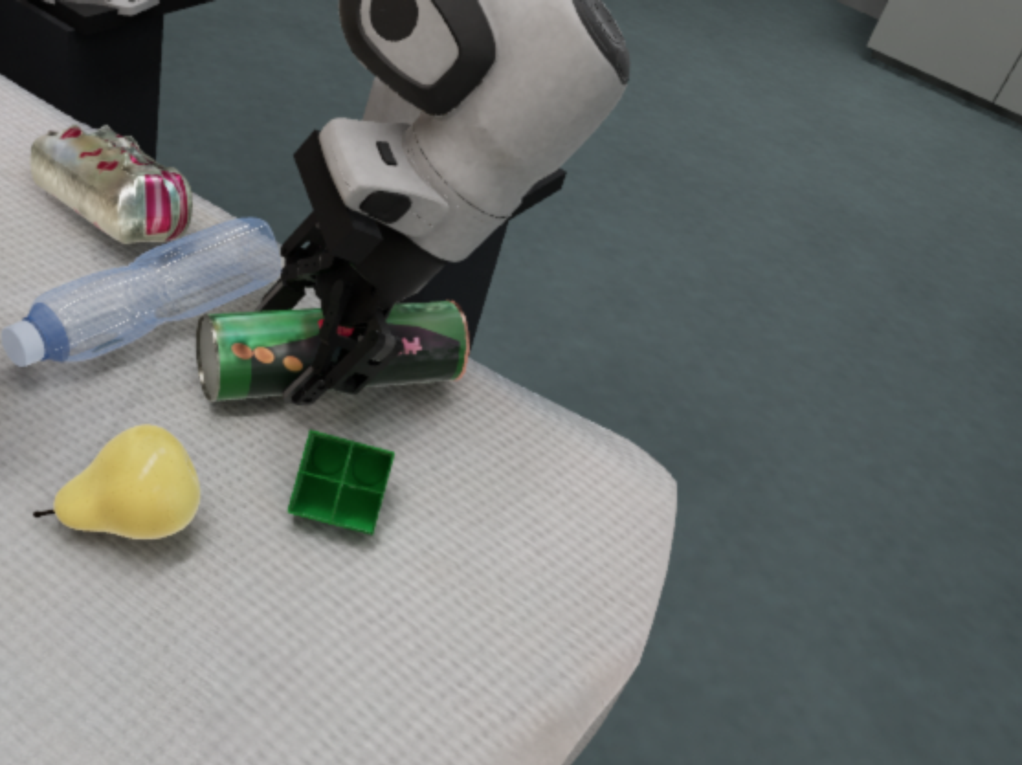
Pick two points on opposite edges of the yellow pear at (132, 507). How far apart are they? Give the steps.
Physical size ≈ 6.3 cm
Opposite edges: (91, 463), (160, 537)
Apparent size = √((160 - 91)² + (537 - 463)²) = 101 px
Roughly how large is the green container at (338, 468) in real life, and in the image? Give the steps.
Physical size ≈ 5.9 cm
Opposite edges: (330, 524), (352, 440)
Apparent size = √((352 - 330)² + (524 - 440)²) = 87 px
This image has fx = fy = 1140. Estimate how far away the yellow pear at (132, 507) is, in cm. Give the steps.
Distance from the camera = focal length × physical size / apparent size = 1140 × 6.3 / 101 = 71.1 cm
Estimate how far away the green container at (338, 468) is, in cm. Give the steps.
Distance from the camera = focal length × physical size / apparent size = 1140 × 5.9 / 87 = 77.3 cm
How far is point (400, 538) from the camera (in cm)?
79.4
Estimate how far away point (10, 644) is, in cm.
66.5
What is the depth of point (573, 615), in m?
0.777
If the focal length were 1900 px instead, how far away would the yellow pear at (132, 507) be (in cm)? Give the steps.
Distance from the camera = focal length × physical size / apparent size = 1900 × 6.3 / 101 = 118.5 cm
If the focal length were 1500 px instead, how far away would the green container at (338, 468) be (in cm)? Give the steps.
Distance from the camera = focal length × physical size / apparent size = 1500 × 5.9 / 87 = 101.7 cm
